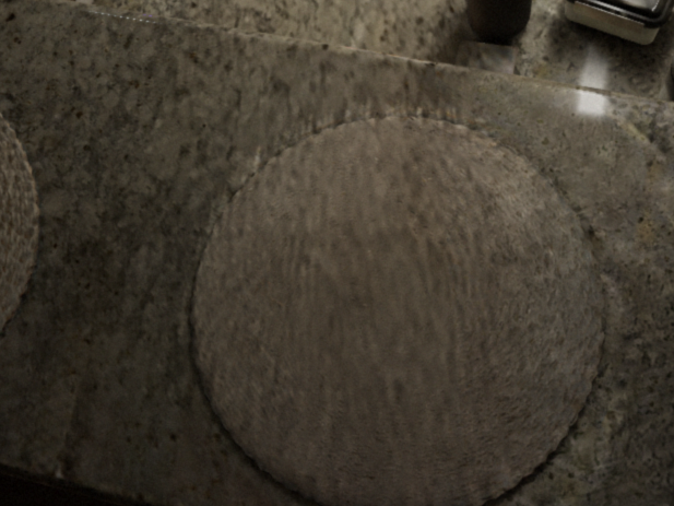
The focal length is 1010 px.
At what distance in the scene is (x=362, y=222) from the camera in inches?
38.71

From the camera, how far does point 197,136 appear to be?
40.81 inches

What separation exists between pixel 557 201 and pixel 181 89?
1.321ft

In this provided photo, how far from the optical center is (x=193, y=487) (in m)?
0.943

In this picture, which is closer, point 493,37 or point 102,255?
point 102,255

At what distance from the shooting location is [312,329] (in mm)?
962

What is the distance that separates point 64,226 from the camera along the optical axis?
40.57 inches

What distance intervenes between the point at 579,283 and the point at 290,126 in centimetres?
32.7

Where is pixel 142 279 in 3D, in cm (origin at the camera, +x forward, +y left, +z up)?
(100.4, 19.5, -2.6)

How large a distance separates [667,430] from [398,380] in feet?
0.801

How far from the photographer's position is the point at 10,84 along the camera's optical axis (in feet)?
3.552

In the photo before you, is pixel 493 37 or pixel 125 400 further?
pixel 493 37

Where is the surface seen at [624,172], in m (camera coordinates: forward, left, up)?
(0.965, -0.274, 0.077)

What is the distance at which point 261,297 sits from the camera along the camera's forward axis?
97.8 centimetres

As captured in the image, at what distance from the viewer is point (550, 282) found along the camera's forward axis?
94.3cm

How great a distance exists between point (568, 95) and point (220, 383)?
0.440 m

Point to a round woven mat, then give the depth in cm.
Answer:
(411, 246), 97.0 cm

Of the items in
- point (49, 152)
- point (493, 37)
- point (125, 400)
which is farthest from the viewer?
point (493, 37)
